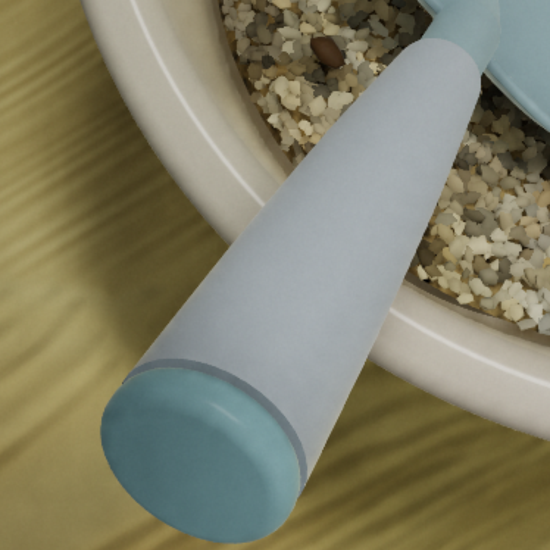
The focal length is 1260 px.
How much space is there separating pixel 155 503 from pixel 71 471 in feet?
0.757

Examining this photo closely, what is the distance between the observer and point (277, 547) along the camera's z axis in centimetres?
36.9

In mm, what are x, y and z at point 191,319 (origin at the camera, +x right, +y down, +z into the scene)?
(-10, 5, 149)

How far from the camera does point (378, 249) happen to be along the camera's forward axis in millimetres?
165

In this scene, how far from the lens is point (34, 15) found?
1.253ft

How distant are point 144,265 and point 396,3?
14.6 cm

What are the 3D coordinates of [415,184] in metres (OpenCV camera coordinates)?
(0.020, -0.013, 0.178)

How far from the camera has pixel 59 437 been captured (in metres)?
0.374

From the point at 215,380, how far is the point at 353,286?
27 mm

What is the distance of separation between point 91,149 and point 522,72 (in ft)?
0.555

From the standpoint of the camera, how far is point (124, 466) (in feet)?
0.485

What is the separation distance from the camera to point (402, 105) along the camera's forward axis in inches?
7.39

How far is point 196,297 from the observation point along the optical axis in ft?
0.505

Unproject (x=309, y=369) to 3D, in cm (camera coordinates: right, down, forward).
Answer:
(0.4, 1.1, 14.6)

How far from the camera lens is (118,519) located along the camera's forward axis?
1.221 ft

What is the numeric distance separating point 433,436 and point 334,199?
213 mm

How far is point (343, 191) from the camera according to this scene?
16.8 centimetres

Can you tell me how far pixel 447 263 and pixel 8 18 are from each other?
196mm
